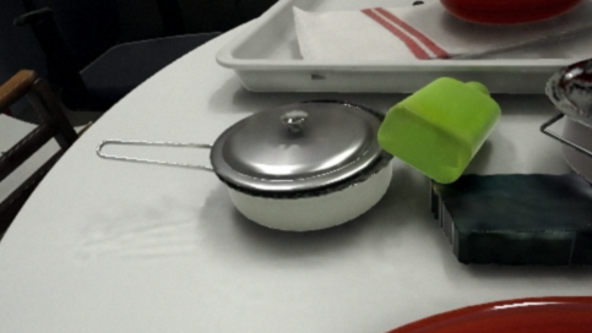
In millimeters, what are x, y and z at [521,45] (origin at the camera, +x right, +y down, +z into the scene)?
(171, -92, 380)

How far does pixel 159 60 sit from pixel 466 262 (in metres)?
1.467

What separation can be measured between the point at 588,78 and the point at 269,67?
0.201m

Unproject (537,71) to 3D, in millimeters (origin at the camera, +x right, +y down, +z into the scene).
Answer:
(146, -58, 303)

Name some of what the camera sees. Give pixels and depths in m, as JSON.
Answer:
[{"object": "dark green sponge", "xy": [520, 222], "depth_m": 0.206}, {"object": "green bottle", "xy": [433, 146], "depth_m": 0.225}]

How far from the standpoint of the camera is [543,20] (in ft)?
1.320

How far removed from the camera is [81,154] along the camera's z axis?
357 millimetres

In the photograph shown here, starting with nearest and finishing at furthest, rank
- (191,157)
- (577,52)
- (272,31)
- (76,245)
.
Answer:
(76,245) → (191,157) → (577,52) → (272,31)

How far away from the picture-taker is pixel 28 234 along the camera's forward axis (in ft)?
0.930

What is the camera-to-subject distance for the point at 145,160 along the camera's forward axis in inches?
10.74

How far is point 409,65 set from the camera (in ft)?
1.071

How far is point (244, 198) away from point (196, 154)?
9.6cm

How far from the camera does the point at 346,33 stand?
42.4 cm

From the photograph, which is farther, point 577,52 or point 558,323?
point 577,52

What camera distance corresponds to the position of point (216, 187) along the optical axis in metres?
0.295

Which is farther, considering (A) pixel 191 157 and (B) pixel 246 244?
(A) pixel 191 157

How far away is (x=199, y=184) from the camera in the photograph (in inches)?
11.84

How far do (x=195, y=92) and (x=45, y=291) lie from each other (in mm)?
222
